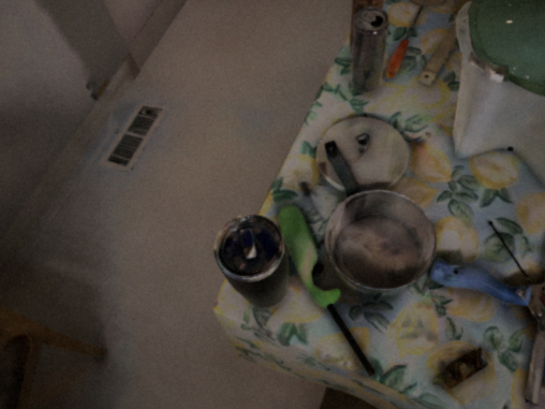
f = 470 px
Estimate how far the slotted turner seen at (398, 57) lies from pixel (13, 266) in the physical scene. Measure in cm.
Approximately 148.3 cm.
Next: the green utensil seen at (303, 249) or pixel (13, 266), which is closer to the camera?
The green utensil seen at (303, 249).
Work out how far the green utensil seen at (303, 249) is from the black tumbler seen at (248, 240). Measure in cm.
Approximately 16.2 cm.
Estimate the distance between the camera and the slotted turner seen at (398, 57). Measure in cm.
Approximately 89.9 cm.
Camera-to-tall silver can seen at (374, 37) range? Measure in cm.
Approximately 75.5 cm.
The black tumbler seen at (248, 240) — depth? Measure in cm.
Approximately 58.0 cm.
